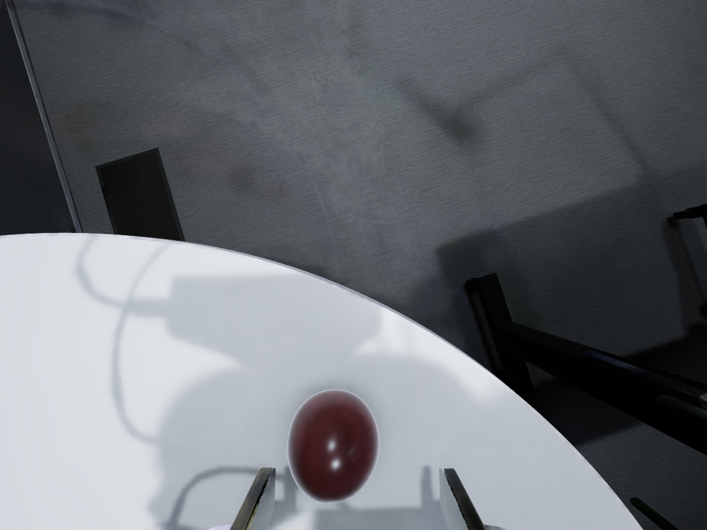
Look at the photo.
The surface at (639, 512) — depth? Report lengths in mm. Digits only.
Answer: 897
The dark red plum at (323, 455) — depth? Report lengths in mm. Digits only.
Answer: 120
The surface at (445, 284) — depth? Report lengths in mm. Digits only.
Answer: 923
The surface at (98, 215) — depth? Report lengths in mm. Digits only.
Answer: 916
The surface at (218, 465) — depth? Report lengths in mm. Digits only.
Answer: 164
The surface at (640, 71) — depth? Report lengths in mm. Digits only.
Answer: 969
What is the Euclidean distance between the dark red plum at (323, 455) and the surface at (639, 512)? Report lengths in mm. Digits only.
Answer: 1587
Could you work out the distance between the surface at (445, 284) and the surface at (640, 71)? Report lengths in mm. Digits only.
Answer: 1195
